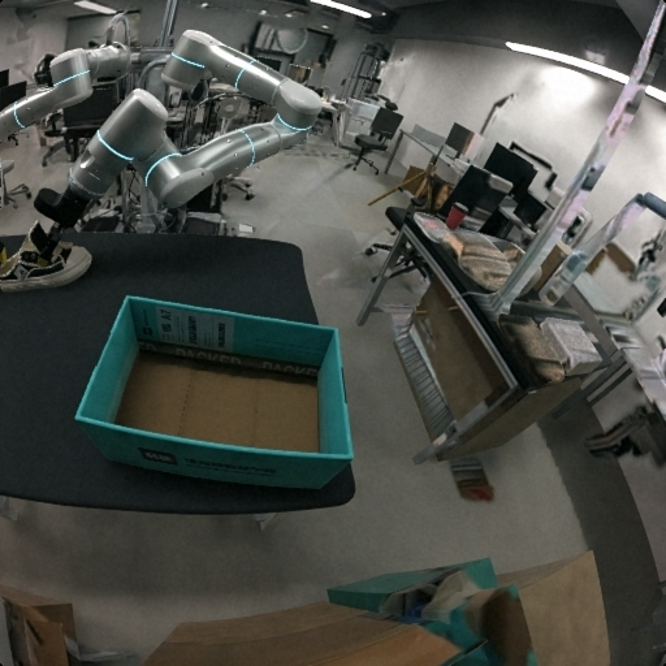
The distance from the camera to the turquoise shoebox at pixel (x=288, y=414) is 21.6 in.
The distance from the camera to the striped lumpy bag at pixel (x=481, y=256) is 44.9 in.
The distance from the camera to the brown rounded slab at pixel (x=541, y=371) is 34.0 in.
